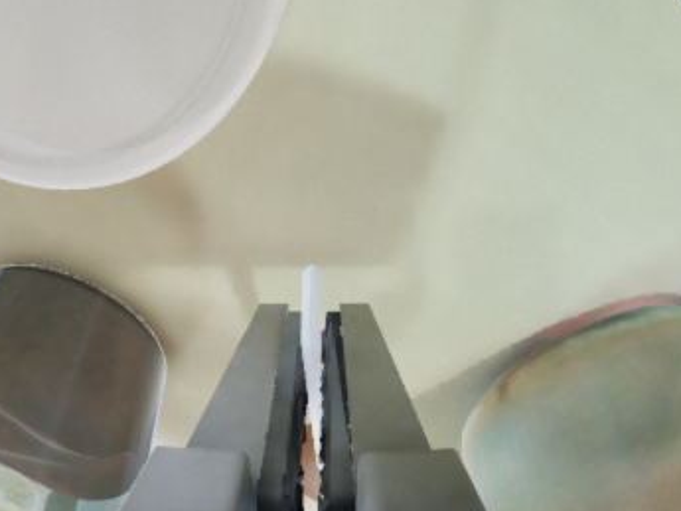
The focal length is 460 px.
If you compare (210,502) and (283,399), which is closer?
(210,502)

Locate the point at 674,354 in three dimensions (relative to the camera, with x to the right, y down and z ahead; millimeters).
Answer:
(108, 30, 120)

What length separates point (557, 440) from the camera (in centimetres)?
12.6

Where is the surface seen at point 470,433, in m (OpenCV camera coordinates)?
(0.051, 0.069, 0.166)

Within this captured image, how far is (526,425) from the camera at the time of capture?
13.8 centimetres

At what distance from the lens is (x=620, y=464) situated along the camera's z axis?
0.355 ft

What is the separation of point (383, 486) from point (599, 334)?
0.460 feet

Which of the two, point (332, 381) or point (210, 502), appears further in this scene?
point (332, 381)

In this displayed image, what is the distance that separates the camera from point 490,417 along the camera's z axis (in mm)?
154

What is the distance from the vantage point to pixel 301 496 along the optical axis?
0.044 meters

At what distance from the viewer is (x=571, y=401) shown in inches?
5.11

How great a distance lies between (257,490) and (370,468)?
0.010 metres

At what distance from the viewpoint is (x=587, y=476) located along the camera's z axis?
113 millimetres

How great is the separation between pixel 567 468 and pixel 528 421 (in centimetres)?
2.3

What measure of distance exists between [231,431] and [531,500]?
12.4 cm

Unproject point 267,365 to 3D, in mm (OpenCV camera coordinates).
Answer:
(-8, 13, 51)

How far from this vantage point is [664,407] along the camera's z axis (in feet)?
0.363

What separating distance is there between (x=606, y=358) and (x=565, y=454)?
0.112 feet

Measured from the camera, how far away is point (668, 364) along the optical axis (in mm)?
118

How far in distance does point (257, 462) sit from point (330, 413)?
0.010 meters

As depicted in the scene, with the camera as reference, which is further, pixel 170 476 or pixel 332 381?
pixel 332 381
